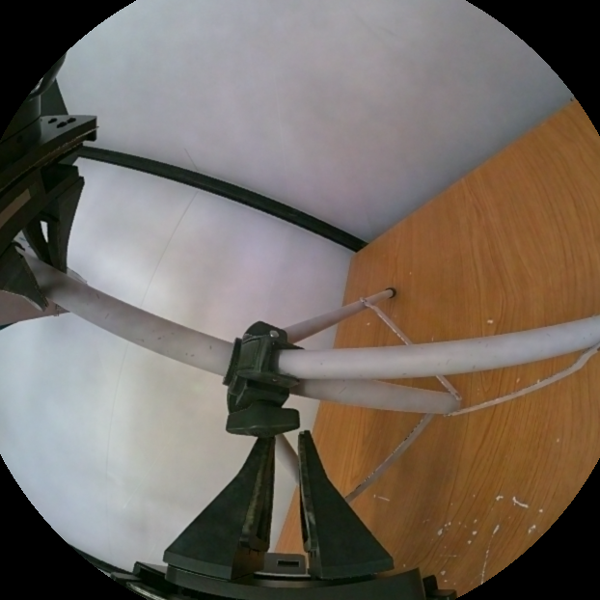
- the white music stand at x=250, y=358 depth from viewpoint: 0.096 m.
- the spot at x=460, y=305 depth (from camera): 0.246 m.
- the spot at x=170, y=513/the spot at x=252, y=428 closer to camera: The spot at x=252, y=428.
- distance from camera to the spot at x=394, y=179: 0.402 m.
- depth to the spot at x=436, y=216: 0.331 m.
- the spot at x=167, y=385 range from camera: 0.420 m.
